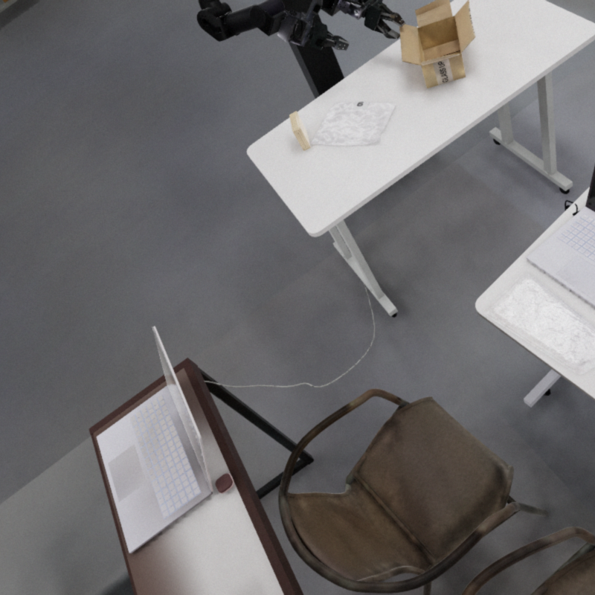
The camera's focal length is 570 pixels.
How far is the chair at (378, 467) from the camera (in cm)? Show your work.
Physical span: about 52.8 cm
Edge pixels: (339, 409), (447, 570)
Span in the image = sqrt((447 - 339)^2 + (570 - 409)^2) = 194 px
Distance from the camera = focal length * physical span / span in the image = 570 * 52.8 / 194 = 155.1 cm
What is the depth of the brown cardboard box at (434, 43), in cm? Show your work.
Physical span: about 25.6 cm
Edge pixels: (401, 50), (475, 36)
Span in the image = sqrt((475 - 401)^2 + (50 - 36)^2) = 75 px
Distance from the camera = focal length * physical span / span in the image = 570 * 25.6 / 75 = 194.6 cm
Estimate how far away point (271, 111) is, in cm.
369.0
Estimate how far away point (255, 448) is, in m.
2.46
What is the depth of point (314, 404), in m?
2.47
